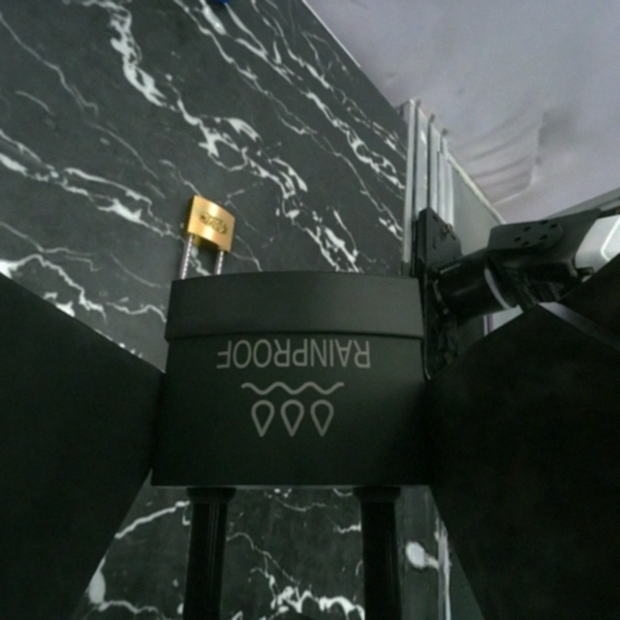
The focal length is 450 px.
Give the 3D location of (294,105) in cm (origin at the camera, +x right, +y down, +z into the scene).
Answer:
(-1.4, -17.3, 37.8)

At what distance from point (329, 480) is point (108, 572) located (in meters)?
0.153

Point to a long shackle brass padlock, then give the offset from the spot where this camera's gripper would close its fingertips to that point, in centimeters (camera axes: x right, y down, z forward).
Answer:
(207, 223), offset (-5.5, -6.4, 15.9)

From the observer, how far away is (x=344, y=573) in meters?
0.271

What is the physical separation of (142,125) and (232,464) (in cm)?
23.8

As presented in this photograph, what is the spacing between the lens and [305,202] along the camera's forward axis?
35.0cm

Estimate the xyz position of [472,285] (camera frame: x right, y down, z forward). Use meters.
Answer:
(0.143, -0.022, 0.395)

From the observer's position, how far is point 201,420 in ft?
0.290

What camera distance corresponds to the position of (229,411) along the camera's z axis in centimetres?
8.8

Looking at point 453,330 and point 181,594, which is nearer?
point 181,594

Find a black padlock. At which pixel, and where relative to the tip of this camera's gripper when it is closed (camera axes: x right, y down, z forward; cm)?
[228,392], offset (-1.3, 0.3, -1.0)

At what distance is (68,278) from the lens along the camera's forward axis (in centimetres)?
20.5

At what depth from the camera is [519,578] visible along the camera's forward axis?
2.17 inches

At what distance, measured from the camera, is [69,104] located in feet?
0.758

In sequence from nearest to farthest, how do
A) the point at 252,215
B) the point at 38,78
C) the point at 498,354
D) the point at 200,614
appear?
the point at 498,354 < the point at 200,614 < the point at 38,78 < the point at 252,215

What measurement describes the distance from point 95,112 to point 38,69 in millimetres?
30

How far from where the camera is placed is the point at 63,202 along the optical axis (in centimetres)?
21.4

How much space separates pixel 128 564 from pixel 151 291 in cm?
12.6

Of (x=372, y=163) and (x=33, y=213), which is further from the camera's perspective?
(x=372, y=163)
